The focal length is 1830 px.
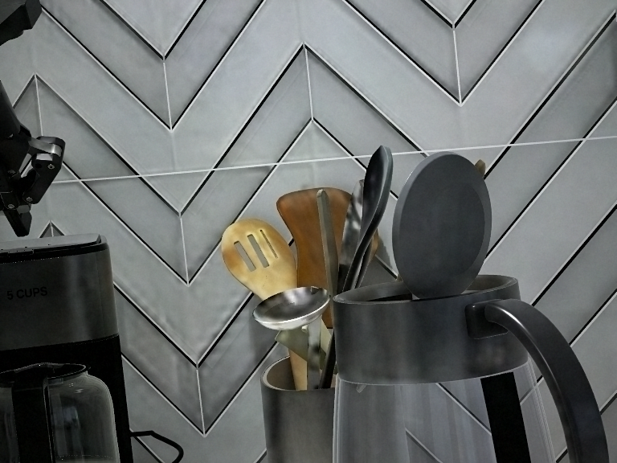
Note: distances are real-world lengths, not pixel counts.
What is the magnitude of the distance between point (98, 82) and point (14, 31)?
1.158 ft

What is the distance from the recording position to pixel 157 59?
5.733 ft

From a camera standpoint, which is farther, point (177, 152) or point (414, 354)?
point (177, 152)

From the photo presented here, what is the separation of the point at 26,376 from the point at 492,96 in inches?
18.45

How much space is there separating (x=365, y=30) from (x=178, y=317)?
34.1 centimetres

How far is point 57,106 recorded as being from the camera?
1.80 metres

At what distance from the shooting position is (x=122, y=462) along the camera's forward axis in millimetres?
1640

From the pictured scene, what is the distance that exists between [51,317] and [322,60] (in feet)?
1.16

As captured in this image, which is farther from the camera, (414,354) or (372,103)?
(372,103)

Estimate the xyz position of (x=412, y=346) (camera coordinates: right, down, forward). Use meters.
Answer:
(0.064, 0.071, 1.133)

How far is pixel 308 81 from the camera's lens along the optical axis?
1.68 meters

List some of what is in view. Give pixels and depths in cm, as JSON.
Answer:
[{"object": "black power cord", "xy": [181, 451], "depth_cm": 172.3}, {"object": "long narrow utensil", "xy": [328, 257], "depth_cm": 135.6}, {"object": "pale wooden spoon", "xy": [261, 282], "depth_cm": 163.2}, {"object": "black spoon", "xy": [377, 194], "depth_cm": 127.8}, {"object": "glass electric kettle", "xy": [444, 377], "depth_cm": 113.2}, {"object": "steel ladle", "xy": [306, 306], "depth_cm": 138.8}]

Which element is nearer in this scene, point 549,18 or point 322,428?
point 322,428

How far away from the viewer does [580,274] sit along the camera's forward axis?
1583mm

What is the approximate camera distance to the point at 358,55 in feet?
5.42

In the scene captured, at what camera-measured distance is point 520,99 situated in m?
1.59

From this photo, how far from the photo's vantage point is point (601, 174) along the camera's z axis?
1.56 m

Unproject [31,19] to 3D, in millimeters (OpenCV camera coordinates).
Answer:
(-216, -166, 1434)
